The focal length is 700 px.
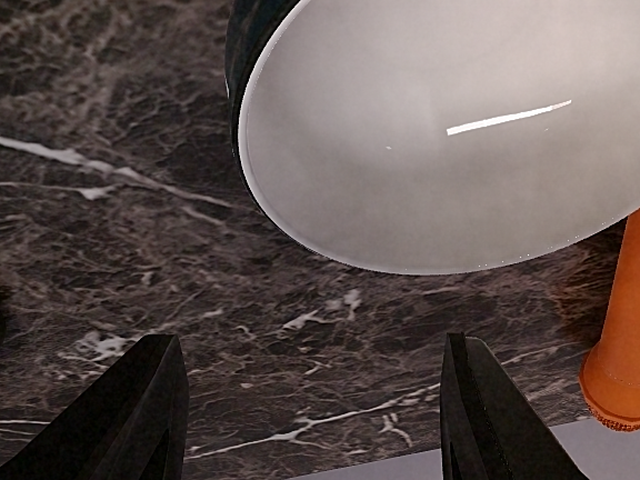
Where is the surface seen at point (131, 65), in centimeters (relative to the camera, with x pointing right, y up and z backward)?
(-5.4, 5.0, -20.3)

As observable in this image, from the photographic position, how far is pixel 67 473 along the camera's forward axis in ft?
0.24

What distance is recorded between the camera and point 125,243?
27.1cm

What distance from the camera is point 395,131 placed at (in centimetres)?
20.6

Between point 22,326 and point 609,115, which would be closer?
point 609,115

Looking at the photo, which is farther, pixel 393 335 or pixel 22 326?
pixel 393 335

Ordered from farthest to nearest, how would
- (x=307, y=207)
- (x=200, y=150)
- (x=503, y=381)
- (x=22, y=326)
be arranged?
(x=22, y=326) → (x=200, y=150) → (x=307, y=207) → (x=503, y=381)

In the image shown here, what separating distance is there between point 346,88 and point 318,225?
0.140 ft

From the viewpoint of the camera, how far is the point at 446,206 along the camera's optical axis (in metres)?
0.20

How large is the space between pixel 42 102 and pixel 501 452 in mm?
182

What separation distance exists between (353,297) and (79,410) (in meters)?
0.24

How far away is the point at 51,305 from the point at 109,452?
0.24 meters

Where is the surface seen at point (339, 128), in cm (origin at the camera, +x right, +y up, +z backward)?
(0.6, 3.2, -19.9)

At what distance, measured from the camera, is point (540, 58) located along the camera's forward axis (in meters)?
0.20

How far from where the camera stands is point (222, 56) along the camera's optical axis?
0.668 ft

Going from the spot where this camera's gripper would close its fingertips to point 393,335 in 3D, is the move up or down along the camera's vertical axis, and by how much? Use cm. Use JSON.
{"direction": "down", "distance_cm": 2.8}

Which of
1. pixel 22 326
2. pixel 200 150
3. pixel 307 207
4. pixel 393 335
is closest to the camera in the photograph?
pixel 307 207

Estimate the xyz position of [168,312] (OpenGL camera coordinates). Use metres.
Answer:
(-0.067, -0.032, -0.315)

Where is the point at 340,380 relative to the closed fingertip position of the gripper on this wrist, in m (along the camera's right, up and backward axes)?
(0.012, -0.059, -0.285)

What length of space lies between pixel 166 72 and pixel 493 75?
96 mm

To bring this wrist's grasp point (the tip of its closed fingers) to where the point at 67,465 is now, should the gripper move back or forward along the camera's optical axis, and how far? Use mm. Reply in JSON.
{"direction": "back", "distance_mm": 35}

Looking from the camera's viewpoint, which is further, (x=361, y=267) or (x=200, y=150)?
(x=200, y=150)

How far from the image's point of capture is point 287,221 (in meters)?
0.17

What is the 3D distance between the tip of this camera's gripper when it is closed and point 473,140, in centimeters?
12.1

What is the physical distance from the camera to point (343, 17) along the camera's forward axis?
0.18 m

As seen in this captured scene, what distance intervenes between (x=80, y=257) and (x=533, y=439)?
23.0 cm

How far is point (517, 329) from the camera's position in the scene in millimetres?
367
